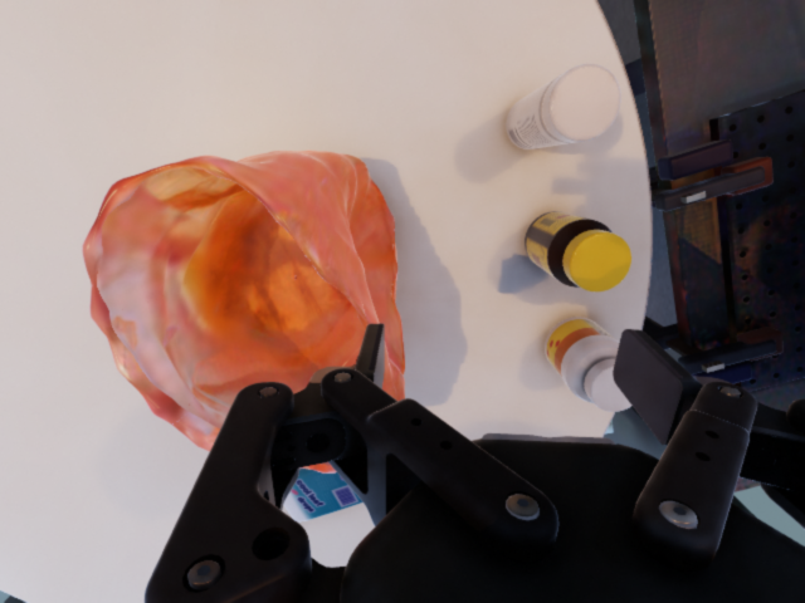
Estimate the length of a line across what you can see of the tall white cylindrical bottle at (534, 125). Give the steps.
Physical span ≈ 3.9 cm
Opposite edges: (528, 94), (540, 148)
Span in the image = √((540 - 528)² + (148 - 94)²) = 55 px
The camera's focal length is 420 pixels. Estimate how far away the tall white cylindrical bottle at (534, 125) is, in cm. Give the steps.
Depth = focal length × physical span / span in the image = 420 × 3.9 / 55 = 29.8 cm
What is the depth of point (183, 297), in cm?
34.9
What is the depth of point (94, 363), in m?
0.428
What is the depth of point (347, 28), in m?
0.338
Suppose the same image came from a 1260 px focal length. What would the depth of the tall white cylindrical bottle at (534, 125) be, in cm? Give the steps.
Depth = focal length × physical span / span in the image = 1260 × 3.9 / 55 = 89.3 cm
